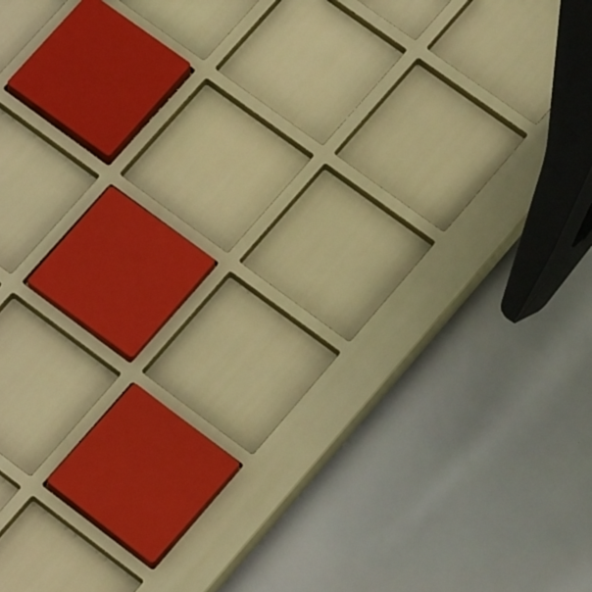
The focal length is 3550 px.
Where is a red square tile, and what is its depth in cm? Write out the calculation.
Location: (151, 455)
Edges: (88, 433), (197, 518)
Size in the image = √((197 - 88)² + (518 - 433)²) = 138 px
Actual size ≈ 2.6 cm
Depth = focal length × actual size / size in the image = 3550 × 2.6 / 138 = 66.9 cm
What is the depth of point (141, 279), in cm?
67.4
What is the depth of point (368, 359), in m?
0.669
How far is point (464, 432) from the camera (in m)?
0.671
